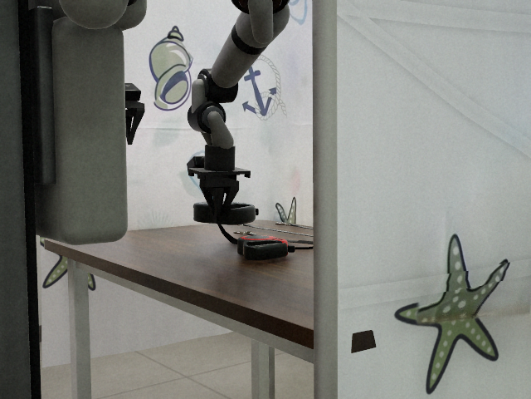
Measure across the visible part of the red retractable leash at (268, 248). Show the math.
Actual size ≈ 10.8 cm
Edges: (237, 248), (295, 248)
Size in the image = 295 - 237 = 58 px
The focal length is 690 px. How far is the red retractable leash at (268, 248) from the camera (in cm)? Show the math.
Depth = focal length * actual size / size in the image = 690 * 10.8 / 58 = 128.5 cm
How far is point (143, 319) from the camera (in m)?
1.71
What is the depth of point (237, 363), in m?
2.99
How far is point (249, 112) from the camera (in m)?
1.86
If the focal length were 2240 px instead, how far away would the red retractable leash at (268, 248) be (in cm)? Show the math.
Depth = focal length * actual size / size in the image = 2240 * 10.8 / 58 = 417.1 cm
